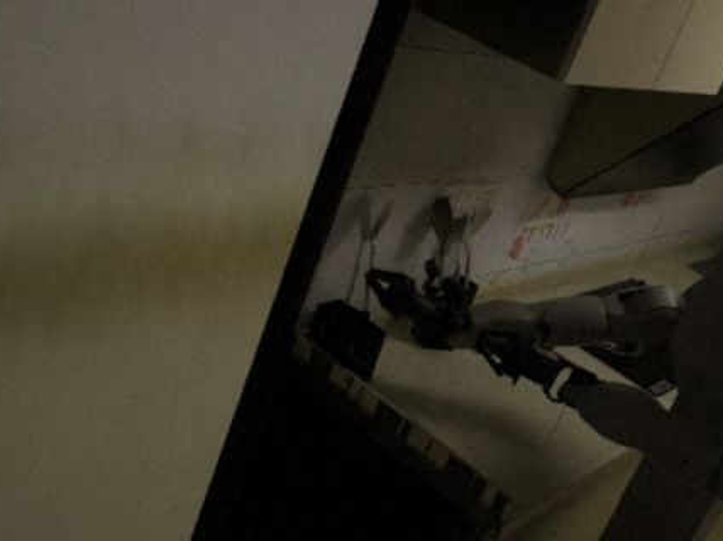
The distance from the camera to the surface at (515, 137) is 2.41 m.
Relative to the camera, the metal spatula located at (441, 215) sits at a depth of 2.26 m.
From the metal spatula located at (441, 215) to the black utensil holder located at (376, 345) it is 0.36 m.
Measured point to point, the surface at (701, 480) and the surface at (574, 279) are 1.51 m apart.
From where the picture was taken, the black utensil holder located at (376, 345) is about 2.09 m away.
